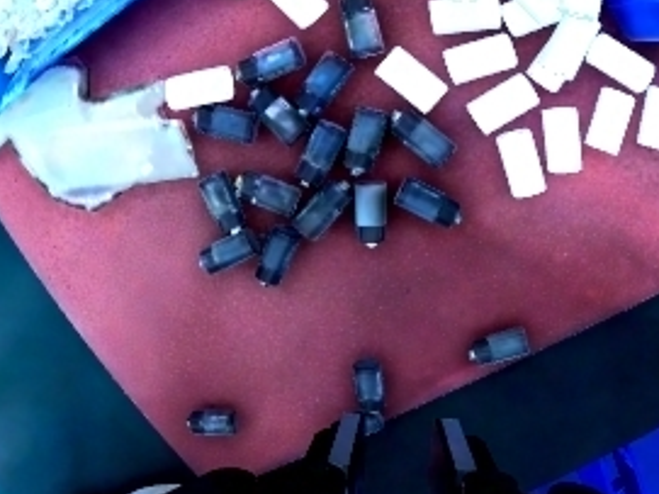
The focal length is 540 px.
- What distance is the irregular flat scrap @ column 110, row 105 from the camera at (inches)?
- approximately 8.5 in
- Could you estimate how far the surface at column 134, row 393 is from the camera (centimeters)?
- approximately 26.4 cm
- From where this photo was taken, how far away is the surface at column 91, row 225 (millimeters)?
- approximately 237 mm
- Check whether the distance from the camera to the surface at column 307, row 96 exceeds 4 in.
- yes
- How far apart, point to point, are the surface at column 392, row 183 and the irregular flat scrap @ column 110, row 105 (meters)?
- approximately 0.123 m
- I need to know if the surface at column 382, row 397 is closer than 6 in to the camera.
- no
